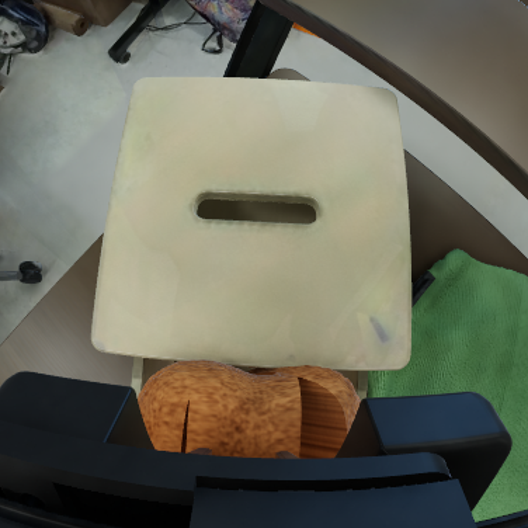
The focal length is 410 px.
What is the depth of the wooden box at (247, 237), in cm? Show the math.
True span ~ 14.7 cm
Edge pixels: (103, 236), (409, 240)
Span in the image = sqrt((409 - 103)**2 + (240 - 236)**2) = 306 px
Distance from the camera = focal length * true span / span in the image = 410 * 14.7 / 306 = 19.7 cm
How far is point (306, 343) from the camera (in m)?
0.174
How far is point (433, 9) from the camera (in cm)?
20.7
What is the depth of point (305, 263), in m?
0.184
